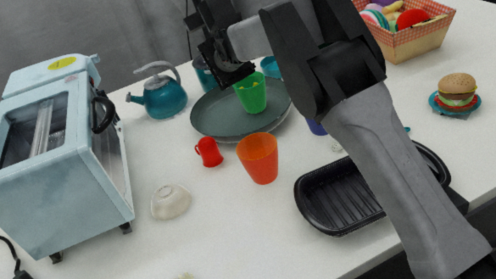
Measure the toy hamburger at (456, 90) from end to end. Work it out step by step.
True size ≈ 7.9 cm
Endpoints: (456, 72), (456, 112)
Size in pixels = 112 - 72 = 40 px
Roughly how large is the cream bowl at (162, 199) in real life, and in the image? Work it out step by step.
True size ≈ 7.5 cm
Endpoints: (150, 201), (191, 201)
Size in pixels = 191 - 150 = 41 px
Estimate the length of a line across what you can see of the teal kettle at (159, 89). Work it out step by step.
True size ≈ 13.5 cm
Endpoints: (133, 102), (180, 80)
Size in pixels = √((180 - 133)² + (102 - 80)²) = 52 px
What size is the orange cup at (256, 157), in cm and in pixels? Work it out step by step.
True size ≈ 9.5 cm
Endpoints: (256, 133), (256, 182)
Size in pixels = 182 - 133 = 49 px
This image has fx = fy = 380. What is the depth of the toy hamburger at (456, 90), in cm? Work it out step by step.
Distance = focal length × true size / size in pixels = 380 × 7.9 / 40 = 75.0 cm
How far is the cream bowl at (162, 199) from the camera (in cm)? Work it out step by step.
Distance = focal length × true size / size in pixels = 380 × 7.5 / 41 = 69.5 cm
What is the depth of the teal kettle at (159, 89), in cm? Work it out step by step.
Distance = focal length × true size / size in pixels = 380 × 13.5 / 52 = 98.7 cm
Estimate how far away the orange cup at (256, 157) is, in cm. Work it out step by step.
Distance = focal length × true size / size in pixels = 380 × 9.5 / 49 = 73.7 cm
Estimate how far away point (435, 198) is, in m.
0.36
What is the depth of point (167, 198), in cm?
70.1
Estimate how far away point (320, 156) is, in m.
0.75
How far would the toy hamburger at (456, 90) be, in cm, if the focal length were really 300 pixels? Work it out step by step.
Distance = focal length × true size / size in pixels = 300 × 7.9 / 40 = 59.2 cm
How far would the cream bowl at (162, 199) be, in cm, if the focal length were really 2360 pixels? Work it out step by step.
Distance = focal length × true size / size in pixels = 2360 × 7.5 / 41 = 431.7 cm
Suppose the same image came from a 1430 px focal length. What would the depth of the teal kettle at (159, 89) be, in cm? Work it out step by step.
Distance = focal length × true size / size in pixels = 1430 × 13.5 / 52 = 371.2 cm
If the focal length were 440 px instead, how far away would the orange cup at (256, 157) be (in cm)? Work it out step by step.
Distance = focal length × true size / size in pixels = 440 × 9.5 / 49 = 85.3 cm
